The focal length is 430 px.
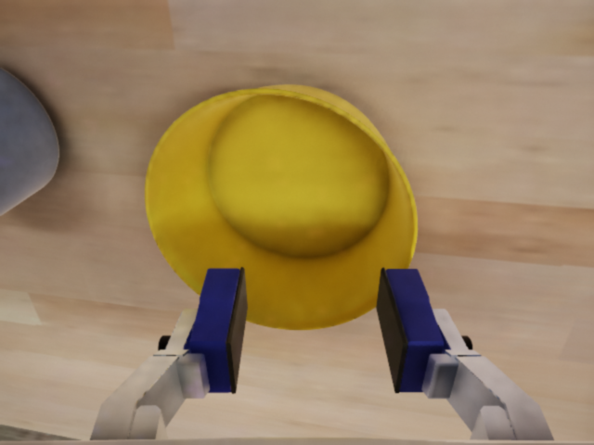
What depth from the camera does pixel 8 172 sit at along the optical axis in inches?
8.07

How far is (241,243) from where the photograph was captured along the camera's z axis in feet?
0.80

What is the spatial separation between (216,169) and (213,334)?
13.0 cm

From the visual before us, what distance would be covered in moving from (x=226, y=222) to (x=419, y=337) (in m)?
0.15

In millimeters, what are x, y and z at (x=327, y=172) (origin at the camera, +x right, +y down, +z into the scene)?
(15, -25, 217)

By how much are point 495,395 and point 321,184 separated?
0.458 feet

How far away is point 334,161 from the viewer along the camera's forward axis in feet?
0.70

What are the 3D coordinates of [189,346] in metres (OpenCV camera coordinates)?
(-0.029, 0.034, 0.117)

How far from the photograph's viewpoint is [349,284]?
21.7 centimetres

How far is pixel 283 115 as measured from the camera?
205 mm

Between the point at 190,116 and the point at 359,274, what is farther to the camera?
the point at 359,274

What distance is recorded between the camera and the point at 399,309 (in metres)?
0.12

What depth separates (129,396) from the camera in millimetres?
98

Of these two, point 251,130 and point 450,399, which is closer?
point 450,399

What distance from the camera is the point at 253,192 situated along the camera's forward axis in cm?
23.1

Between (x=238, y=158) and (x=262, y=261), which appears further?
(x=262, y=261)

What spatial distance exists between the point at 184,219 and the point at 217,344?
0.12 m
